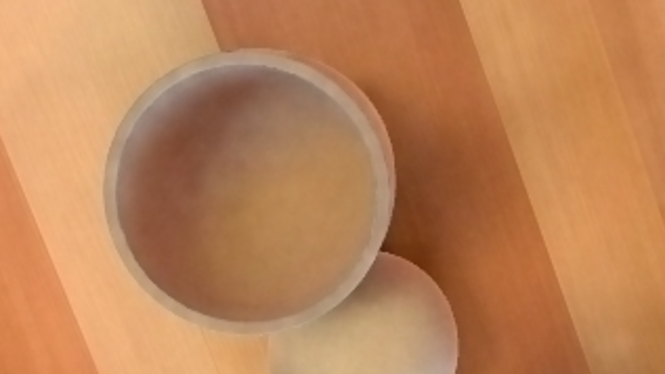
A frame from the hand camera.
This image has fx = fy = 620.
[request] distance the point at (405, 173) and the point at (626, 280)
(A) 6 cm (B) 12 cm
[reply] (A)
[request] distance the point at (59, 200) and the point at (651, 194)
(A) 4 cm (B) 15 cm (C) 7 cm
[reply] (B)
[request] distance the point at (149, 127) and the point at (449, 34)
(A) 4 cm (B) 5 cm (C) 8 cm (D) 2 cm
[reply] (C)
